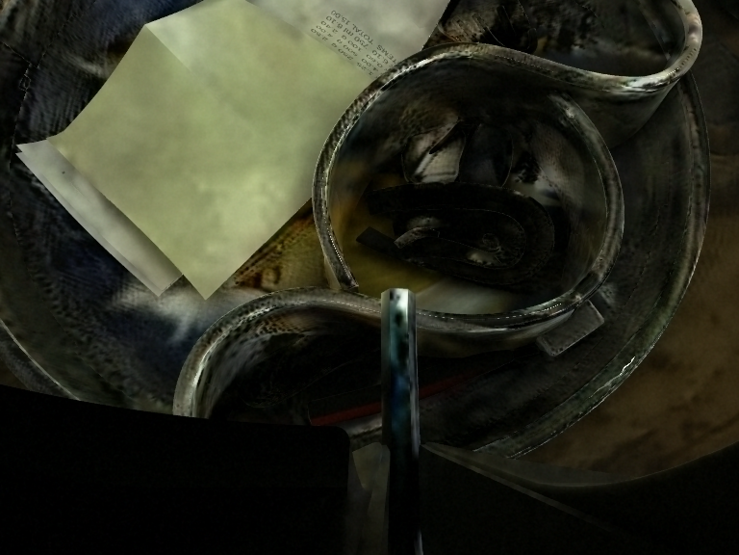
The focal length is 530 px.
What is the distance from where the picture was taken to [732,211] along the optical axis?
0.729 ft

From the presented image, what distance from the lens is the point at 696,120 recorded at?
19.3 centimetres

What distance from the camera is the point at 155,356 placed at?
0.597ft

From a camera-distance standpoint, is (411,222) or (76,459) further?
(411,222)

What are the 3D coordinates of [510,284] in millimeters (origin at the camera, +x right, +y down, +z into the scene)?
(53, 3, 197)

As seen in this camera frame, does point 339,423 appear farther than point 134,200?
No

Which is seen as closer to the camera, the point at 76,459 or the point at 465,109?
the point at 76,459

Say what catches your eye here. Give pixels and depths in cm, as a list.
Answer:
- pale yellow paper [271, 95]: 21.7 cm
- small rectangular block [556, 342]: 17.3 cm

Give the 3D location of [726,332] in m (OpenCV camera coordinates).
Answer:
(0.138, 0.021, 0.203)

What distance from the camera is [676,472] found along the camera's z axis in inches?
0.85

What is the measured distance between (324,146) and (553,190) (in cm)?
9.6

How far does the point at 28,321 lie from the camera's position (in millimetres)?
171

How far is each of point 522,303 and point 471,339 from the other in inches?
1.52

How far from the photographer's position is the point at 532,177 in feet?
0.71

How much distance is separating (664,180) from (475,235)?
73 millimetres

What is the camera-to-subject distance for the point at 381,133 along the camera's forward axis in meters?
0.21

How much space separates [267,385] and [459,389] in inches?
2.51

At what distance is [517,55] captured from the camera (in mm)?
185
